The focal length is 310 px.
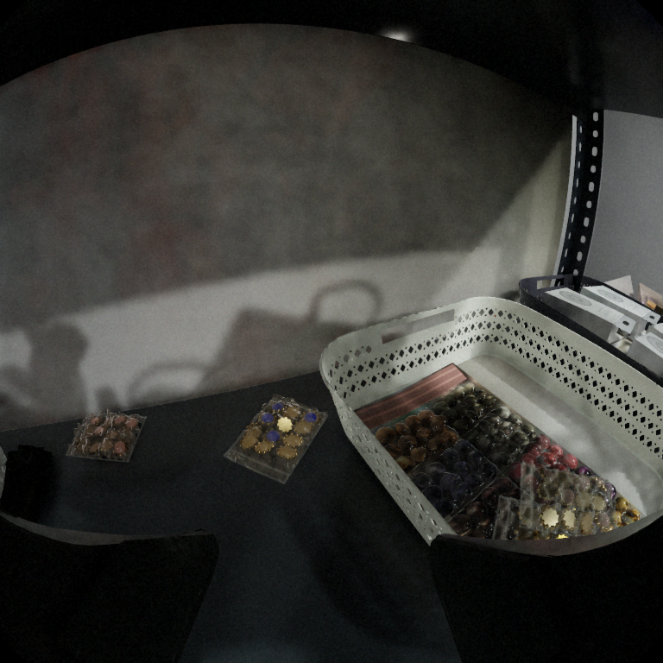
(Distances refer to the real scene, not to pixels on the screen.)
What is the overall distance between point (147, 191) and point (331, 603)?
32.1 cm

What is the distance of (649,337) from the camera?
24.2 cm

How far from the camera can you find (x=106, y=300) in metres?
0.229

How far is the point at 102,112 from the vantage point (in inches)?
6.09

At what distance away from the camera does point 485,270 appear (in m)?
0.378

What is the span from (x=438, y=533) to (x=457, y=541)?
8.8 centimetres

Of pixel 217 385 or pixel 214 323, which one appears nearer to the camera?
pixel 214 323

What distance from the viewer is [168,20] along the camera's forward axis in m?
0.130

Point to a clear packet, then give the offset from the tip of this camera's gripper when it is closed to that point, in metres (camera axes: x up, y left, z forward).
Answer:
(586,504), offset (-0.045, -0.171, 0.046)

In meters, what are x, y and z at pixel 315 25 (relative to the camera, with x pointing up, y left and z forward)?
(0.260, 0.014, 0.172)

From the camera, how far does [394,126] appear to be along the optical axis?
0.815ft

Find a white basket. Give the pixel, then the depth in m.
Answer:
[639,468], 0.170 m

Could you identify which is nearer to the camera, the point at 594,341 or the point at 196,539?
the point at 196,539

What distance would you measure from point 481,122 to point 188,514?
475 millimetres

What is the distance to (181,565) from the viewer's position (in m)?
0.062

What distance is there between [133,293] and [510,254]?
1.520 feet

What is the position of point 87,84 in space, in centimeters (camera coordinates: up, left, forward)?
(19.9, 19.6, 13.5)

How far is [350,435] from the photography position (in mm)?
231

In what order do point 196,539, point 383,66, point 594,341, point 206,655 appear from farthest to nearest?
point 594,341
point 383,66
point 206,655
point 196,539
